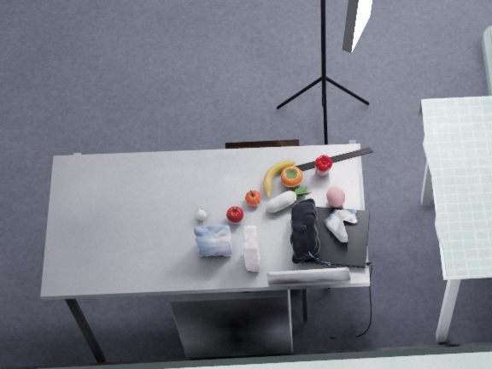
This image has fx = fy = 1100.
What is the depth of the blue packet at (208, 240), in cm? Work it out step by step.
True span ≈ 13.2 cm
Opposite edges: (195, 240), (232, 240)
Apparent span = 232 − 195 = 37 px
Depth = focal length × true span / apparent span = 1100 × 13.2 / 37 = 392.4 cm
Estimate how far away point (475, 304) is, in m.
4.760
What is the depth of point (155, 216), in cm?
415.2
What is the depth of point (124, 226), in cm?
413.0
